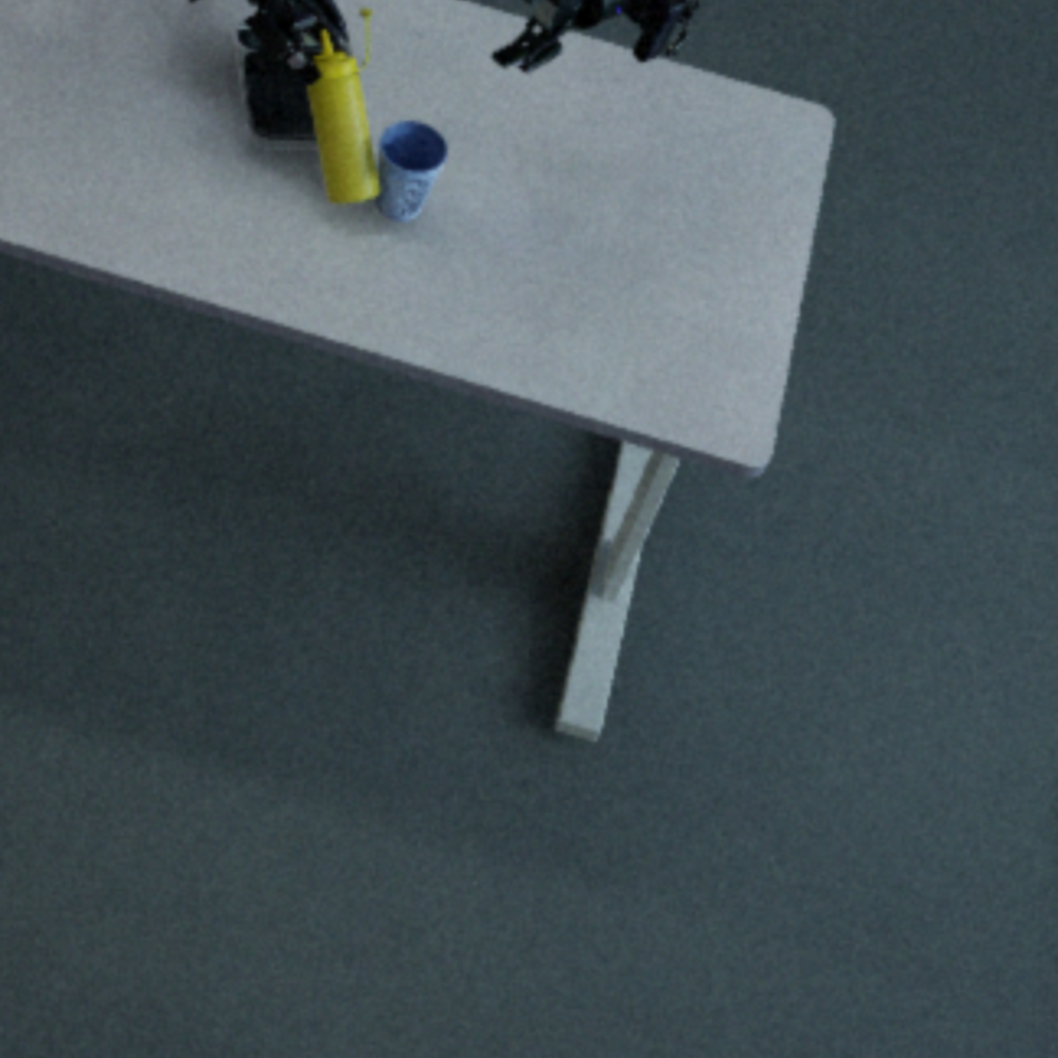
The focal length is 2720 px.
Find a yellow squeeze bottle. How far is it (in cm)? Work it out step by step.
Position in the image: (351, 151)
Endpoints: (333, 80), (355, 201)
Size in pixels = √((355 - 333)² + (201 - 80)²) = 123 px
True size ≈ 14.6 cm
Distance = focal length × true size / size in pixels = 2720 × 14.6 / 123 = 322.9 cm
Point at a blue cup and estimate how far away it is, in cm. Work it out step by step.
Position in the image: (400, 151)
Endpoints: (411, 121), (411, 218)
Size in pixels = 218 - 121 = 97 px
True size ≈ 11.6 cm
Distance = focal length × true size / size in pixels = 2720 × 11.6 / 97 = 325.3 cm
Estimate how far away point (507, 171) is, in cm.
334.7
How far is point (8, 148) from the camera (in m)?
3.260
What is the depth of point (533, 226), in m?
3.296
